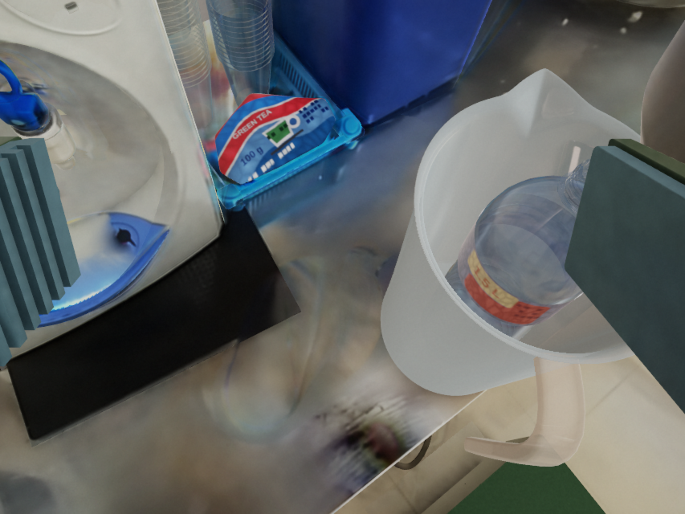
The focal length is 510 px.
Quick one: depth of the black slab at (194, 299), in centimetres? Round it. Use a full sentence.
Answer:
The distance from the camera to the black slab at (194, 299) is 58 centimetres.
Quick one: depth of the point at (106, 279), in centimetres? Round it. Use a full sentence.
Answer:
The distance from the camera to the point at (106, 279) is 49 centimetres.
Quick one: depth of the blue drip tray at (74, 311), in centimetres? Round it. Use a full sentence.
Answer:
The distance from the camera to the blue drip tray at (74, 311) is 47 centimetres.
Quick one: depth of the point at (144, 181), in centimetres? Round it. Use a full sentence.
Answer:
The distance from the camera to the point at (144, 181) is 47 centimetres.
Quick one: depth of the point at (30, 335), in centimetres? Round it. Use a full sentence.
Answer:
The distance from the camera to the point at (30, 335) is 51 centimetres.
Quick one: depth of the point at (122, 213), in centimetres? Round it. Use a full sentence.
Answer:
The distance from the camera to the point at (122, 213) is 50 centimetres.
